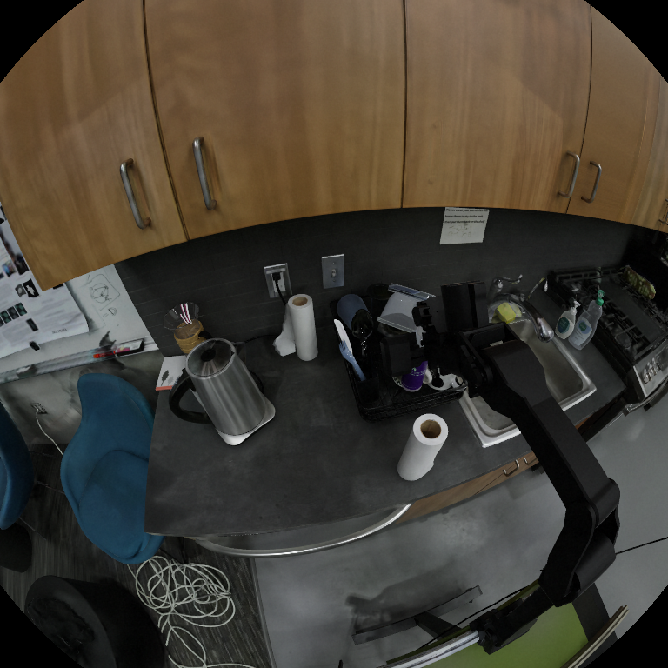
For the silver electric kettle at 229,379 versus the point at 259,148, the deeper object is the silver electric kettle at 229,379.
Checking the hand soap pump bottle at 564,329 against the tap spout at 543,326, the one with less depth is the tap spout.
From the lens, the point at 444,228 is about 805 mm away.
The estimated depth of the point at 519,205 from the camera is 460 mm.
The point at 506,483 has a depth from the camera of 1267 mm.
